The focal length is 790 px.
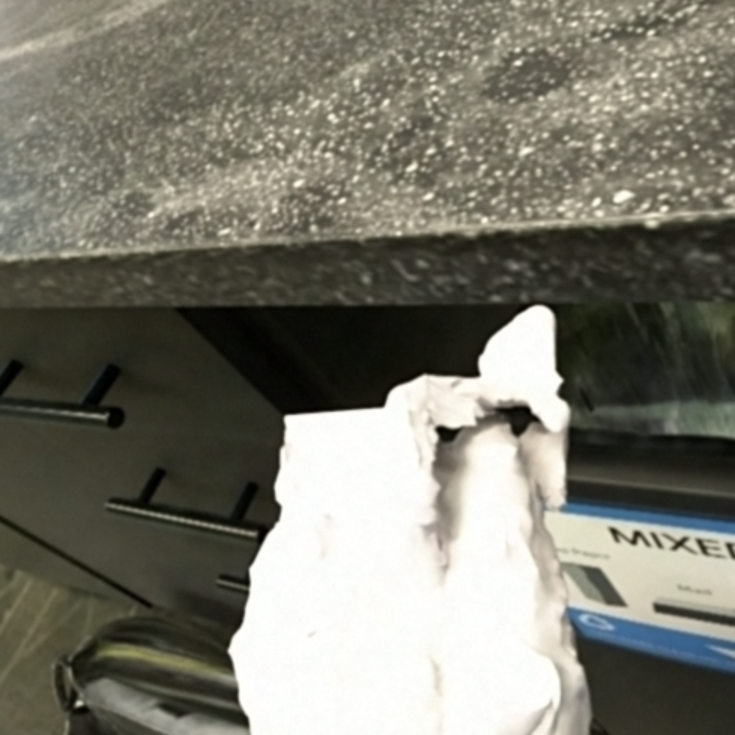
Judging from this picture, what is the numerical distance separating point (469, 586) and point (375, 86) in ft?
0.698

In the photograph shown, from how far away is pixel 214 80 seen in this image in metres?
0.381

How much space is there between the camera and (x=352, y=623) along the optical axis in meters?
0.148

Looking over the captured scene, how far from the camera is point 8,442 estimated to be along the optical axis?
0.725m

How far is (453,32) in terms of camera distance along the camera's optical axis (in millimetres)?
300

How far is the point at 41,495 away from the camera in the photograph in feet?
2.854

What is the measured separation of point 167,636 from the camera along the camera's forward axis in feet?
3.263

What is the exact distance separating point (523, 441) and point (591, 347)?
16.59 inches

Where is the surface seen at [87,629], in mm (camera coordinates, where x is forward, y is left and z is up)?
(1455, 459, -426)

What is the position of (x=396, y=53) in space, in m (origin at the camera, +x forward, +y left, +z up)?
(0.311, -0.012, 0.130)

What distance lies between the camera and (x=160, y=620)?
3.318ft

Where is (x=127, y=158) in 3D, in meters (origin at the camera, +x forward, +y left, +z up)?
(0.371, 0.110, 0.099)

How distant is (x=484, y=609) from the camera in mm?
148

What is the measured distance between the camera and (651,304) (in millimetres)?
658
